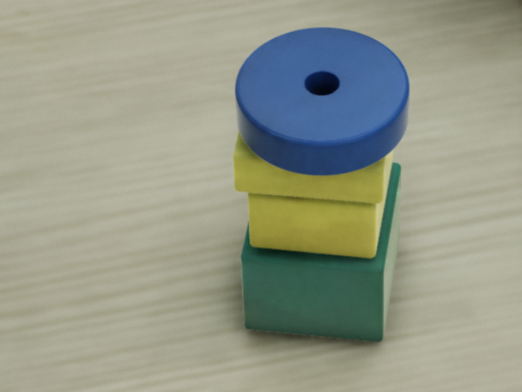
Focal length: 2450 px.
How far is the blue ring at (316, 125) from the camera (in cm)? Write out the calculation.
True size ≈ 3.7 cm
Opposite edges: (235, 101), (409, 101)
Size in pixels = 409 − 235 = 174 px
Depth = focal length × true size ÷ size in pixels = 2450 × 3.7 ÷ 174 = 52.1 cm
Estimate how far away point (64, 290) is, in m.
0.568
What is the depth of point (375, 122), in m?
0.510
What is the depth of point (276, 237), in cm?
53.6
